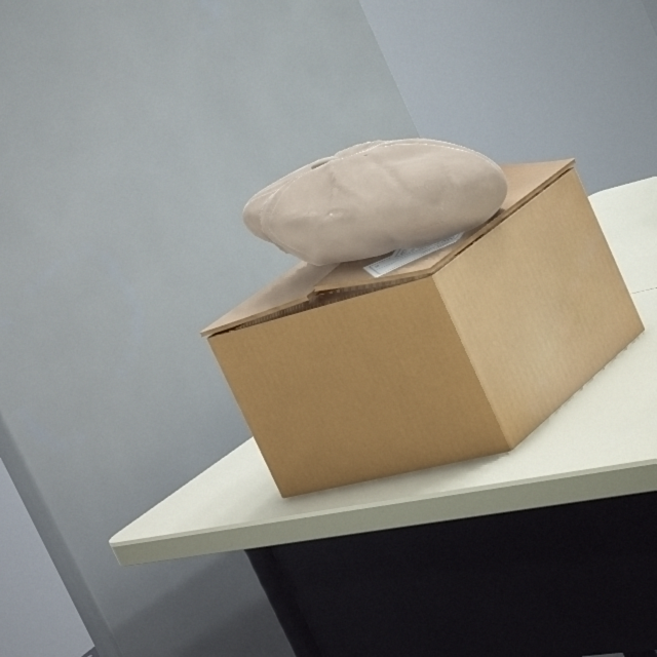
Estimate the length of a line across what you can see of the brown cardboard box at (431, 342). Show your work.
True size ≈ 32.6 cm
Edge pixels: (251, 432), (612, 253)
Size in the image = √((612 − 251)² + (432 − 253)²) = 403 px
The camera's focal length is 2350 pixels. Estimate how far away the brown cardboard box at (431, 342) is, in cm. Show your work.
Distance from the camera = focal length × true size / size in the image = 2350 × 32.6 / 403 = 190.1 cm
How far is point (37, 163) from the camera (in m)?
2.14
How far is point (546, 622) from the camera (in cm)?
188.6
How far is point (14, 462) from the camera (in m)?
2.08
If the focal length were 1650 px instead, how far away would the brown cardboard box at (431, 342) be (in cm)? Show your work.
Distance from the camera = focal length × true size / size in the image = 1650 × 32.6 / 403 = 133.5 cm
